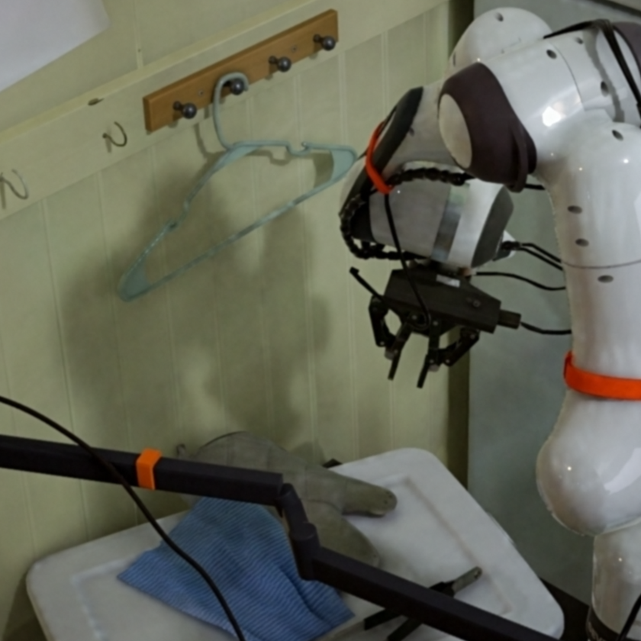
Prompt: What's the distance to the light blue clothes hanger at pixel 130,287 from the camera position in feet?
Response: Approx. 7.8 ft

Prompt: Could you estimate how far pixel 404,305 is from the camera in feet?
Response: Approx. 7.3 ft

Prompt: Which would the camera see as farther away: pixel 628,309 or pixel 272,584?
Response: Pixel 272,584

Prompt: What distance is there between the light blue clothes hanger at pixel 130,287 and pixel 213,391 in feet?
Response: Approx. 1.0 ft

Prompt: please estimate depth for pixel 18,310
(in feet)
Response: Approx. 7.6 ft

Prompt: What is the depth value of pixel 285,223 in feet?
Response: Approx. 8.6 ft

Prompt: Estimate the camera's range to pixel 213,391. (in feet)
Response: Approx. 8.7 ft

